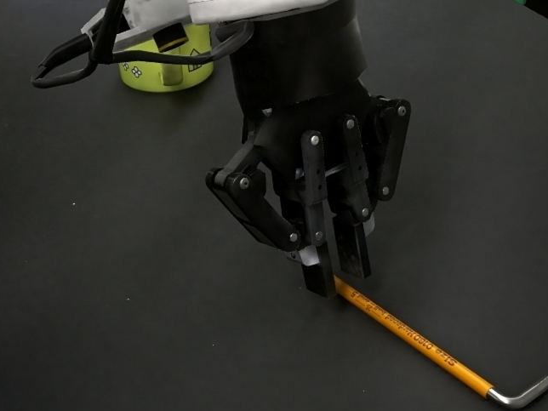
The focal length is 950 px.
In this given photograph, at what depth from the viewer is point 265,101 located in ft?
1.63

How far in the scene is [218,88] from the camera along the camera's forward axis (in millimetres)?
816

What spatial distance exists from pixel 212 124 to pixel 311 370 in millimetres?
292

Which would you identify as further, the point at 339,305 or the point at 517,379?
the point at 339,305

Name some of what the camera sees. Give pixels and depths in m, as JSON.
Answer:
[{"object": "orange hex key", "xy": [533, 390], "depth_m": 0.499}]

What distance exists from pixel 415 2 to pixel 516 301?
46.2 cm

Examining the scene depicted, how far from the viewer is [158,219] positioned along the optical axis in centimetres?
65.9

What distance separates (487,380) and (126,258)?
0.810 feet

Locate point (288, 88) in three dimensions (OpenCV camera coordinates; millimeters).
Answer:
(8, -60, 488)

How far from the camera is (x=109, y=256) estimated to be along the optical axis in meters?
0.63

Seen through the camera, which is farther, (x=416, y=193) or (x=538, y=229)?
(x=416, y=193)

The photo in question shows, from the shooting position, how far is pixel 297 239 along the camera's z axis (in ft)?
1.73

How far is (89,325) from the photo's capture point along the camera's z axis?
572 millimetres

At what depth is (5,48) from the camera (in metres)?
0.91

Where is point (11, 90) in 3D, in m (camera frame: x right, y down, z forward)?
(-0.231, -0.101, 0.835)

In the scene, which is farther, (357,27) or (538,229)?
(538,229)

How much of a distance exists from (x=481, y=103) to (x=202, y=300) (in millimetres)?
316

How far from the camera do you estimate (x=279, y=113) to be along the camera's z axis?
1.655 feet
